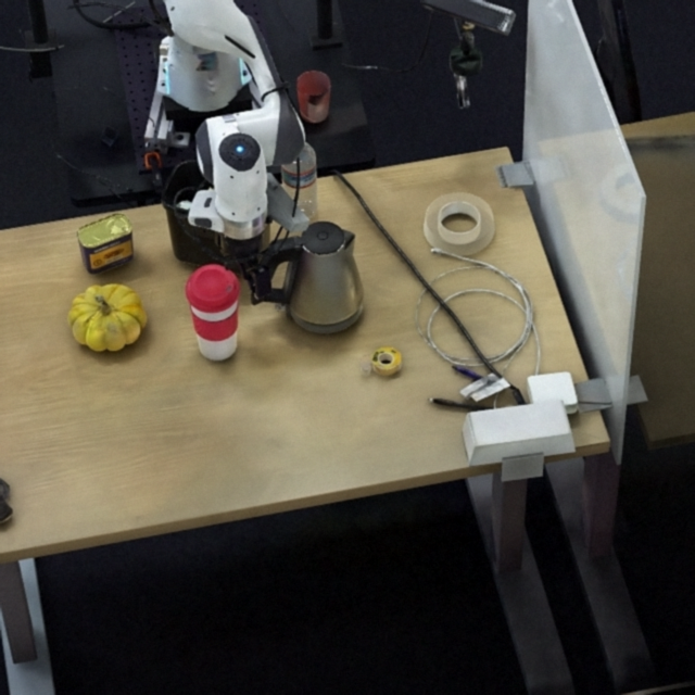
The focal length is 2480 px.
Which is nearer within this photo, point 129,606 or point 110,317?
point 110,317

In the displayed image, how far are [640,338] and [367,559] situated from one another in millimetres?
965

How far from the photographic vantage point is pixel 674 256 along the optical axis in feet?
15.17

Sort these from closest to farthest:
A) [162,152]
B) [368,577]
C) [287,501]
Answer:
[287,501] → [162,152] → [368,577]

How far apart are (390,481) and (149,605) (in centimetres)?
100.2

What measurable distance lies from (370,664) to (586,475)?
0.58m

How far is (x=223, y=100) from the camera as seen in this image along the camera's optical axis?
4.83 meters

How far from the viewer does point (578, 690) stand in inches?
196.24

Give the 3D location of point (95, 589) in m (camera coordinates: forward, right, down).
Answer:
(5.159, -0.524, 0.502)

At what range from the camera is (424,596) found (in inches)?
202.07

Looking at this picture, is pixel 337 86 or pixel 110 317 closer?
pixel 110 317

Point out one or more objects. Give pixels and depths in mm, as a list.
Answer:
- yellow pumpkin [106,323]: 4468 mm
- white box [520,432]: 4297 mm
- red lidded cup [207,283]: 4367 mm
- small tape dispenser [370,359]: 4454 mm

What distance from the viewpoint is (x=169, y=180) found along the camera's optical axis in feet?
14.89

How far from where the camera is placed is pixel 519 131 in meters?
5.97

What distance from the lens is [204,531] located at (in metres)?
5.25

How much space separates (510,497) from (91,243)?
3.270ft

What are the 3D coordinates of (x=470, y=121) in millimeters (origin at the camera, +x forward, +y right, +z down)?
(5995, 298, -547)

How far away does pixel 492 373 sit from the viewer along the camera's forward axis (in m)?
4.43
